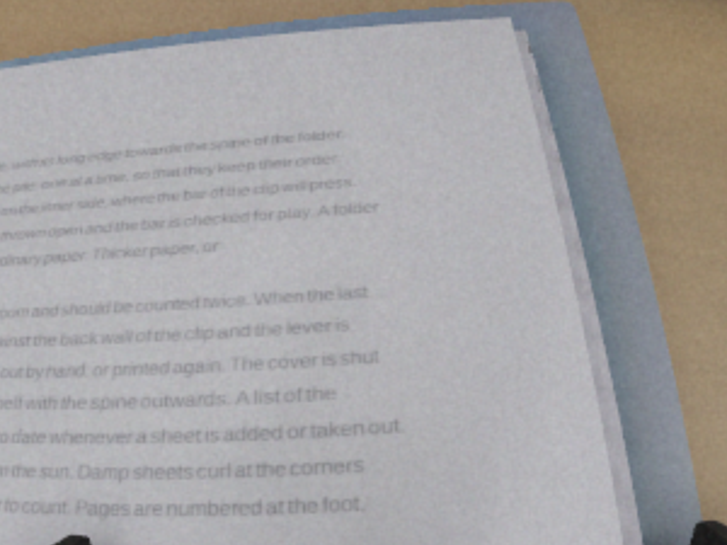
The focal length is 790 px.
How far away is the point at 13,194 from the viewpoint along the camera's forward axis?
6.33 inches

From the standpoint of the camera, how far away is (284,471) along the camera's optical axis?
124mm

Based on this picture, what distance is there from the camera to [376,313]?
0.139 meters

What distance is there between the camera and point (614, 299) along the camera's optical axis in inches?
5.79

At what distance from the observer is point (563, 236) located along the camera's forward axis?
145 mm

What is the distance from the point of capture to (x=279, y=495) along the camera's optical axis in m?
0.122

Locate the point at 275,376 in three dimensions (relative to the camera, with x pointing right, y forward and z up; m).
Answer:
(-0.015, 0.134, -0.018)

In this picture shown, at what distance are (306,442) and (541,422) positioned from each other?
0.038 metres

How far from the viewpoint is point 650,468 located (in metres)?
0.128

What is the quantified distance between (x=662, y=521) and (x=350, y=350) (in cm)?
6.1

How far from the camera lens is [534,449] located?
0.404 ft

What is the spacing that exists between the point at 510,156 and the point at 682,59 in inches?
2.59

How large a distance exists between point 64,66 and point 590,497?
0.503 feet

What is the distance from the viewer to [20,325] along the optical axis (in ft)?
0.468

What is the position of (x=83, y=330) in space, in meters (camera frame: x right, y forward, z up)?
(-0.052, 0.141, -0.011)

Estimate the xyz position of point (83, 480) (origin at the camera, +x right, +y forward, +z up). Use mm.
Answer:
(-47, 125, -35)
